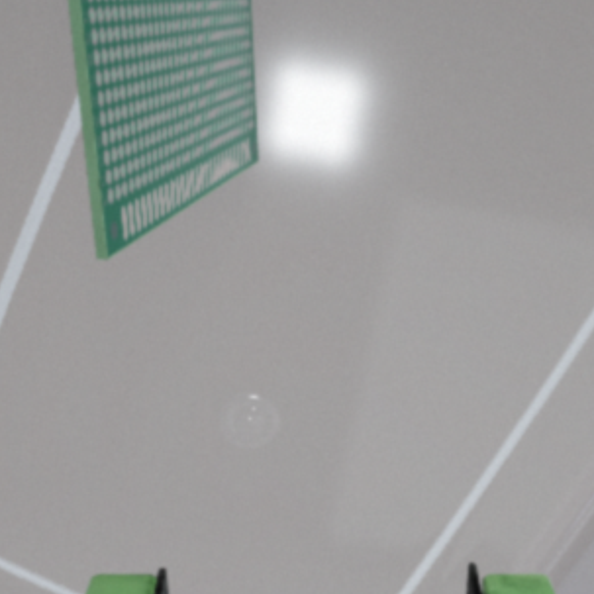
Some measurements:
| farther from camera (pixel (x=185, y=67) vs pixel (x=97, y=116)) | pixel (x=185, y=67) |
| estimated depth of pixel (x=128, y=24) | 14.4 cm |
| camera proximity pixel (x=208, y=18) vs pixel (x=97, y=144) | pixel (x=97, y=144) |
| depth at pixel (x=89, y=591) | 9.7 cm |
